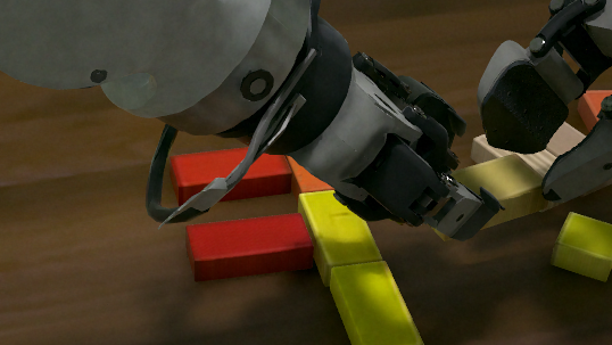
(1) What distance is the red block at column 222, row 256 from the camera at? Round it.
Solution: 57cm
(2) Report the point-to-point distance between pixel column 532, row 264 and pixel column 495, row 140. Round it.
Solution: 7cm
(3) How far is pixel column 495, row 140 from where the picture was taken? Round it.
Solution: 57cm
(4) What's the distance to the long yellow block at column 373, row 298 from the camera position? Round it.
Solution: 55cm
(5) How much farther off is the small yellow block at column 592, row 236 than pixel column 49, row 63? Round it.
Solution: 26cm
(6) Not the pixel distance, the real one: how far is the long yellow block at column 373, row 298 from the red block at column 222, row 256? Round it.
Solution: 8cm
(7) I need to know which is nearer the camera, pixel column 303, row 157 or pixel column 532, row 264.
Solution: pixel column 303, row 157
